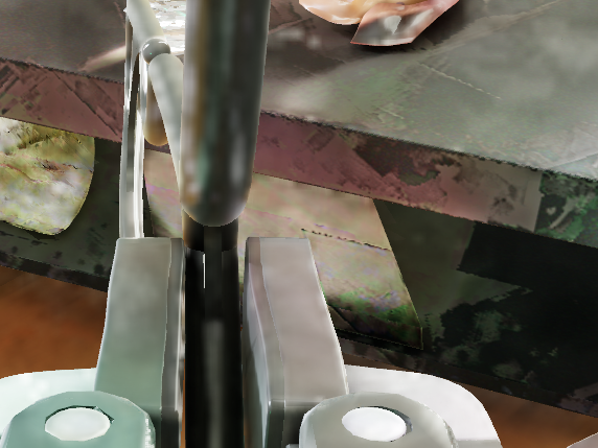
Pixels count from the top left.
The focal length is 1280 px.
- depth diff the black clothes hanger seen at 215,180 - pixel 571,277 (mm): -1004
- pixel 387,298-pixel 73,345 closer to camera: pixel 387,298
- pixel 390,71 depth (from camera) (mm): 893
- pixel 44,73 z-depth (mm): 877
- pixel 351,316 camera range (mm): 1019
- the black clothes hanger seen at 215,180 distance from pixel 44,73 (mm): 800
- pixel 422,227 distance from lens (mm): 1150
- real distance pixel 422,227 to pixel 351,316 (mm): 163
